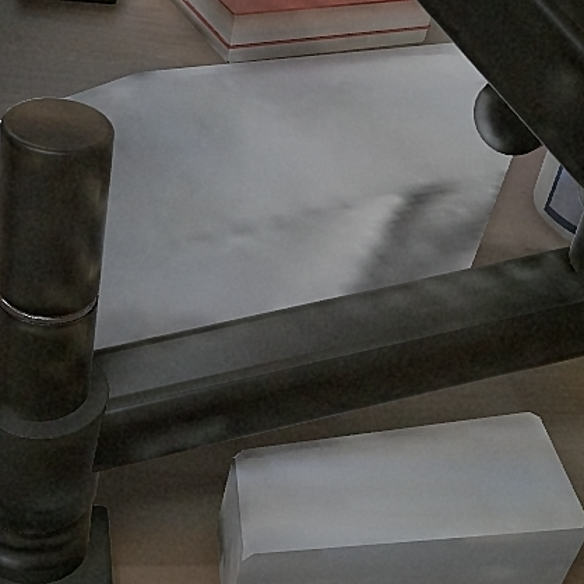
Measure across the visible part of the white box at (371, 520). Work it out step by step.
Actual size ≈ 14.8 cm
Endpoints: (216, 536), (579, 501)
Size in pixels = √((579 − 216)² + (536 − 501)²) = 365 px
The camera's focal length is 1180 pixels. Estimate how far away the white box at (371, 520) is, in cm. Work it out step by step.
Distance from the camera = focal length × actual size ÷ size in pixels = 1180 × 14.8 ÷ 365 = 47.8 cm
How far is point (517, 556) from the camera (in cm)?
47.1
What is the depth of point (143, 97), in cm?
78.2
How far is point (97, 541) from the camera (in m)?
0.476
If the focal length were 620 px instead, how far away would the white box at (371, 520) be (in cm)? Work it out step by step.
Distance from the camera = focal length × actual size ÷ size in pixels = 620 × 14.8 ÷ 365 = 25.1 cm
